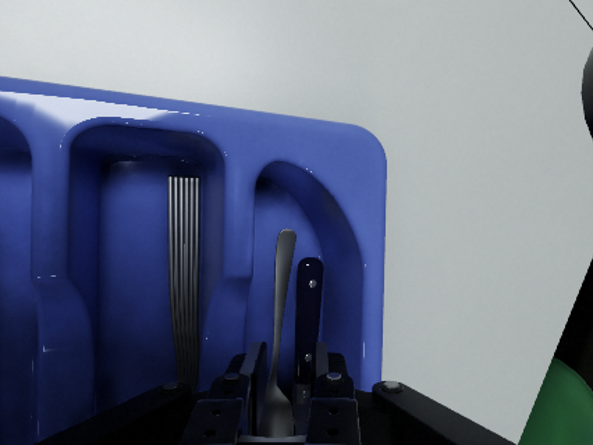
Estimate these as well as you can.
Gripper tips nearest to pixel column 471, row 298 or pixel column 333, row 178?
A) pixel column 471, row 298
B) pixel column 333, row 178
B

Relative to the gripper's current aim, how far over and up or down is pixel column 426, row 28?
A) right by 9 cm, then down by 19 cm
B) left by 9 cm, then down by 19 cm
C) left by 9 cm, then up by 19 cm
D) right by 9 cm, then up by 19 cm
D

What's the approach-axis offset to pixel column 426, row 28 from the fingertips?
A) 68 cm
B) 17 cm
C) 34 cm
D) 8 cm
D

